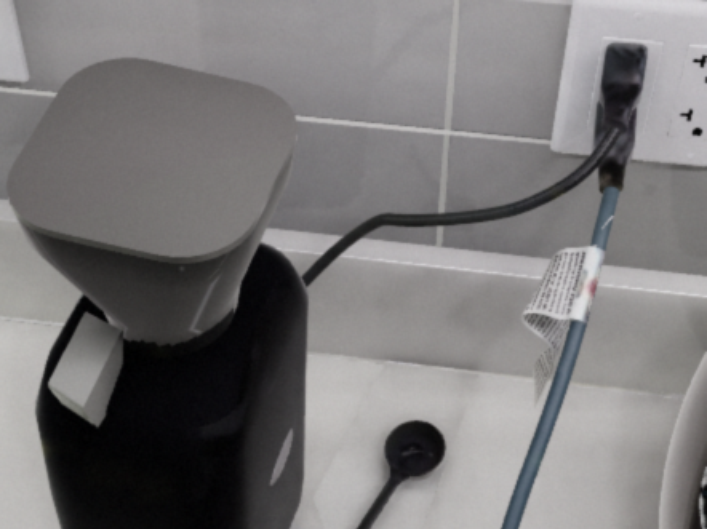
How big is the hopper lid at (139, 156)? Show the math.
Physical size ≈ 12.2 cm
Edge pixels: (32, 132), (274, 188)
Size in the image = √((274 - 32)² + (188 - 132)²) = 248 px
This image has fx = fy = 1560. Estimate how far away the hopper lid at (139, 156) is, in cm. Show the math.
Distance from the camera = focal length × physical size / size in the image = 1560 × 12.2 / 248 = 76.7 cm
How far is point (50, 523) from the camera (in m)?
1.01
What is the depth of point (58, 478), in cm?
83.8
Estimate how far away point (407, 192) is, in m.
0.97
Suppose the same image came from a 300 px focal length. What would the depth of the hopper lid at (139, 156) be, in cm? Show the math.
Distance from the camera = focal length × physical size / size in the image = 300 × 12.2 / 248 = 14.8 cm
